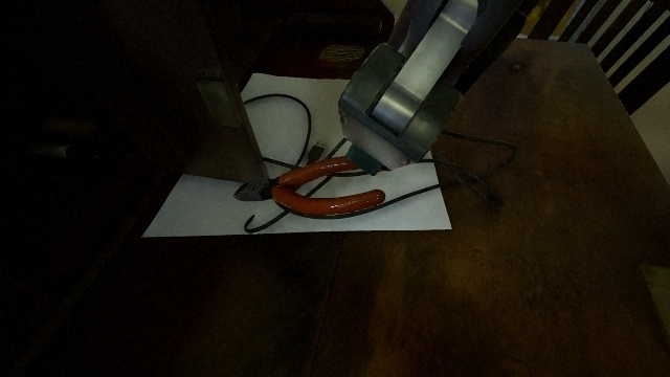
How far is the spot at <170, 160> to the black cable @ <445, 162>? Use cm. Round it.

29 centimeters.

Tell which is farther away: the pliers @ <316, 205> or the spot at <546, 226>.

The spot at <546, 226>.

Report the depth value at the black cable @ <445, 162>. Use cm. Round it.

26 centimeters.

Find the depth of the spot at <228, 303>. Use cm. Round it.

26 centimeters.

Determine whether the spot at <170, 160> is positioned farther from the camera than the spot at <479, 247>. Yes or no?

Yes.

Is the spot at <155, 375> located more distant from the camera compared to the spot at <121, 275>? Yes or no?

No.

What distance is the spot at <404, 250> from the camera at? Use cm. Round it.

28 centimeters.

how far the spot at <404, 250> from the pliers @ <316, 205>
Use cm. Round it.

14 centimeters.

